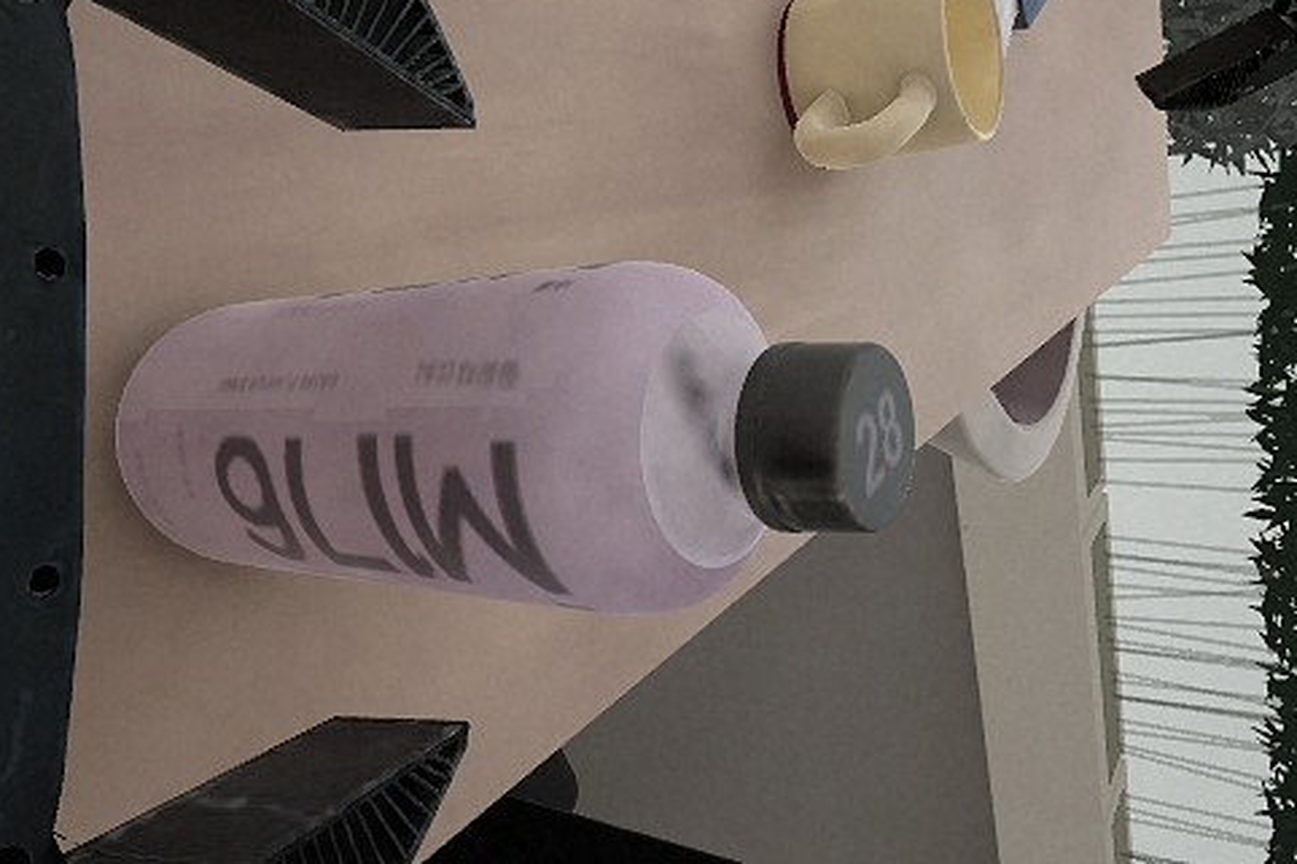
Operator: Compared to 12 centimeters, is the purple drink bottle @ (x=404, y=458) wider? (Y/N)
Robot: N
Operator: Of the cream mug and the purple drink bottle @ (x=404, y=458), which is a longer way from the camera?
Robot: the cream mug
